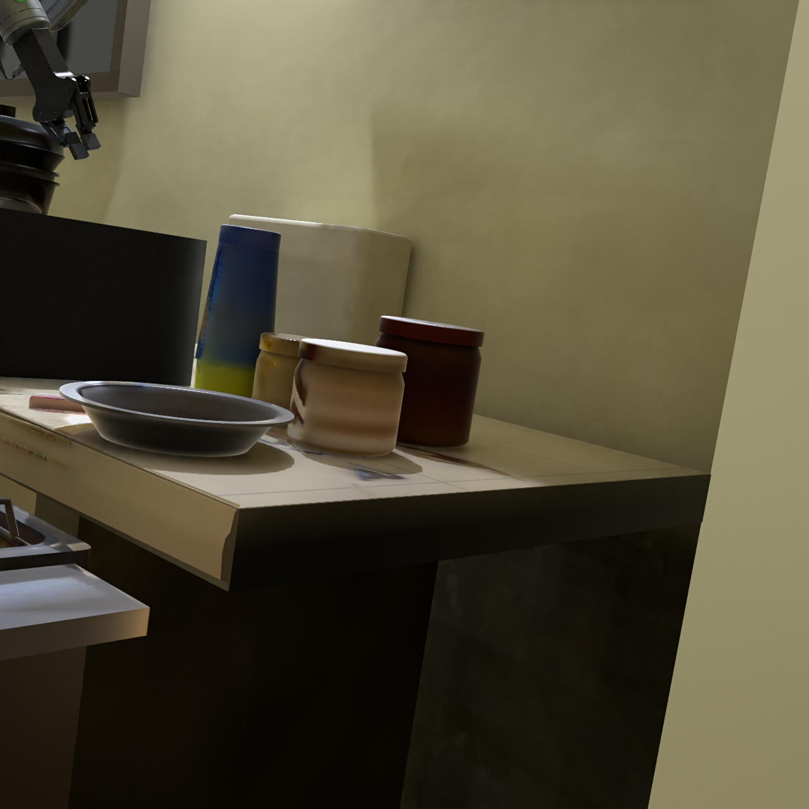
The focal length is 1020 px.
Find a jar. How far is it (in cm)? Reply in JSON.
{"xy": [351, 414], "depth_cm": 97.1}
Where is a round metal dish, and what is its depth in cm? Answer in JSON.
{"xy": [198, 423], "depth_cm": 82.2}
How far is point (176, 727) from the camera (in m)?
1.220
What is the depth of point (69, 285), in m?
1.176
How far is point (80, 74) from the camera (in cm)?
213.4
